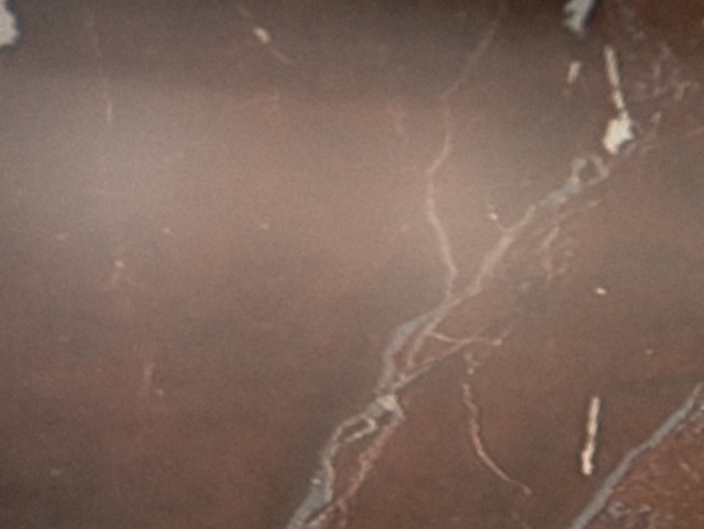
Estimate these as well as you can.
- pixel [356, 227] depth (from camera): 16 cm
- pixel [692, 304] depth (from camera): 16 cm
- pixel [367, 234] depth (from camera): 16 cm
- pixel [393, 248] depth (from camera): 16 cm
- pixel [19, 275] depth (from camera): 16 cm
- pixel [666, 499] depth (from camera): 18 cm
